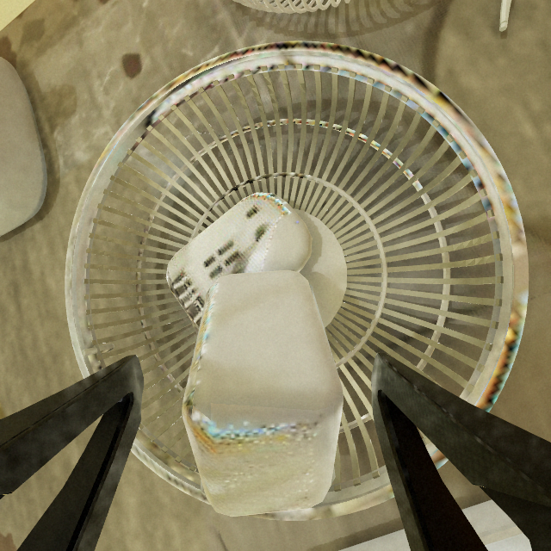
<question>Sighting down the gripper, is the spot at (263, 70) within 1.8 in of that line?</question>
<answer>no</answer>
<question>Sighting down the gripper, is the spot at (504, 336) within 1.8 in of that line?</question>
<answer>no</answer>
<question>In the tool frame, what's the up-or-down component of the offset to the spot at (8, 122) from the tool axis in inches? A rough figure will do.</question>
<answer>up: 3 in</answer>
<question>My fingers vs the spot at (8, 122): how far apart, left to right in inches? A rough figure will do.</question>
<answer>left: 7 in</answer>
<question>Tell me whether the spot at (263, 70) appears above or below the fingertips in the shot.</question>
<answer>above</answer>
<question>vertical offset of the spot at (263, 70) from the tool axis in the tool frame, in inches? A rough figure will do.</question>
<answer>up: 4 in</answer>
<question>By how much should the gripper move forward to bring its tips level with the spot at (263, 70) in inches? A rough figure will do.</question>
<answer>4 in</answer>
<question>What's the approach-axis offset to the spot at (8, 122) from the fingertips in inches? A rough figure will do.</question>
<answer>7 in</answer>
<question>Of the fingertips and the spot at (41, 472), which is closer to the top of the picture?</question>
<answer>the fingertips</answer>
